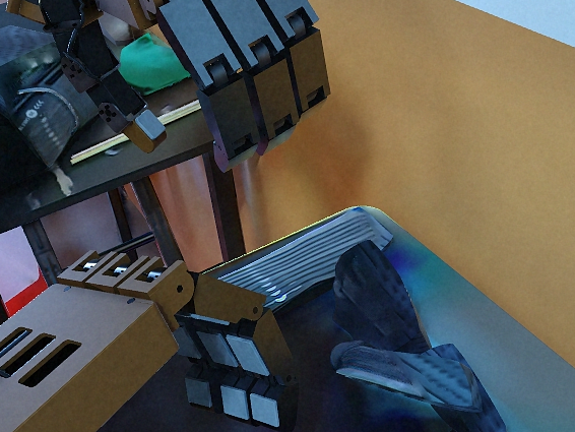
Q1. I'd like to know which is nearer the camera: the pale yellow stick at x=76, y=162 or the spot at x=180, y=86.
A1. pale yellow stick at x=76, y=162

Q2. Is the spot at x=149, y=204 nearer the camera than the spot at x=142, y=118, or is it the reverse?
A2. spot at x=142, y=118

Q3. Less than 100 centimeters between the lens and the spot at x=162, y=348? Answer yes or no.
A3. Yes

